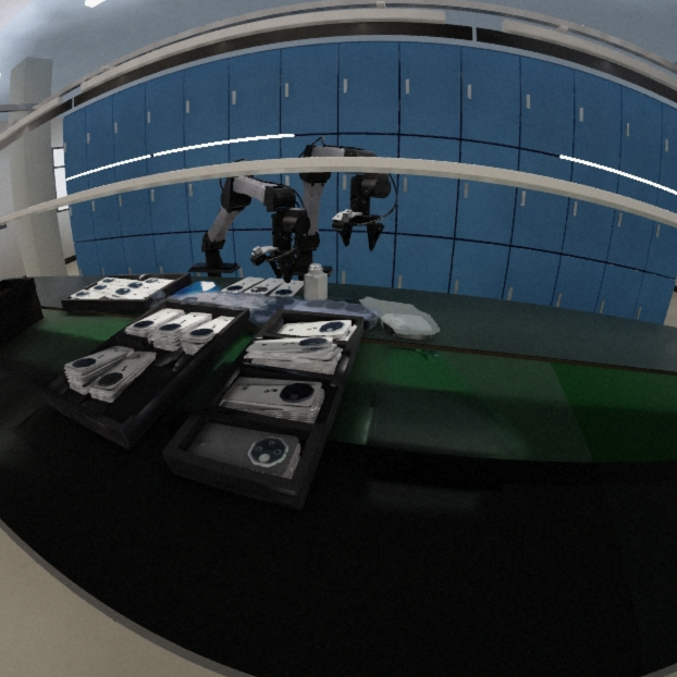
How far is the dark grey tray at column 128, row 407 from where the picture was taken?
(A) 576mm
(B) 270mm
(A) 576mm

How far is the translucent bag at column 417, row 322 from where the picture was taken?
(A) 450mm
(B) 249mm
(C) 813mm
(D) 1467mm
(C) 813mm

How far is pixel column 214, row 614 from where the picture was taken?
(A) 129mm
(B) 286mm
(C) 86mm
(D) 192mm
(B) 286mm

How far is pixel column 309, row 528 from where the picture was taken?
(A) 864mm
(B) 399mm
(B) 399mm

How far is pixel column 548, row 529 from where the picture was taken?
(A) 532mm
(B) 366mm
(B) 366mm

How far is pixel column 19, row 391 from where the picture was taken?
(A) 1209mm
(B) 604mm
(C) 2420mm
(B) 604mm

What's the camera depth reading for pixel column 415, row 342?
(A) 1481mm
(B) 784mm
(B) 784mm

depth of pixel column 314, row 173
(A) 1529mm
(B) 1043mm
(B) 1043mm

